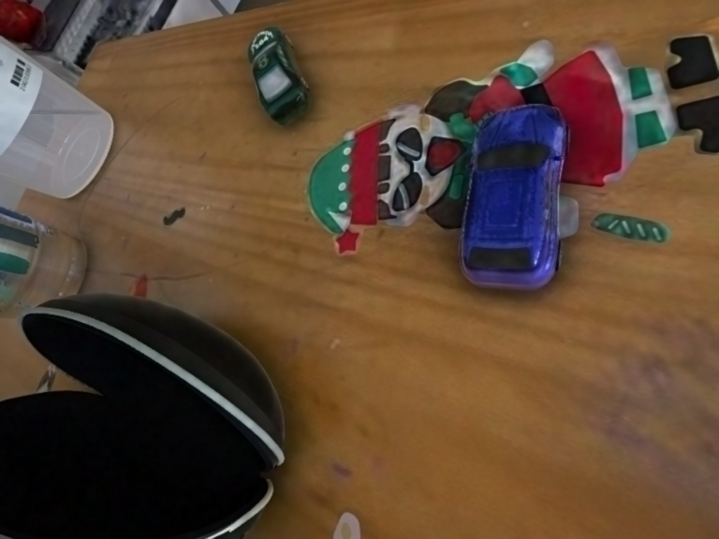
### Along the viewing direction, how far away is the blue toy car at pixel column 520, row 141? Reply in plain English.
Close to 128 millimetres.

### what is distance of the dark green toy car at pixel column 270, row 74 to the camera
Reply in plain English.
Its depth is about 207 millimetres.

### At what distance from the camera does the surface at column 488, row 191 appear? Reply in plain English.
Approximately 125 millimetres.

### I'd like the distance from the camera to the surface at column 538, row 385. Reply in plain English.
123 millimetres from the camera.

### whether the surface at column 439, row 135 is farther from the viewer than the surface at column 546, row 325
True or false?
true

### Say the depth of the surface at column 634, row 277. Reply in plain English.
The camera is 120 millimetres from the surface at column 634, row 277.

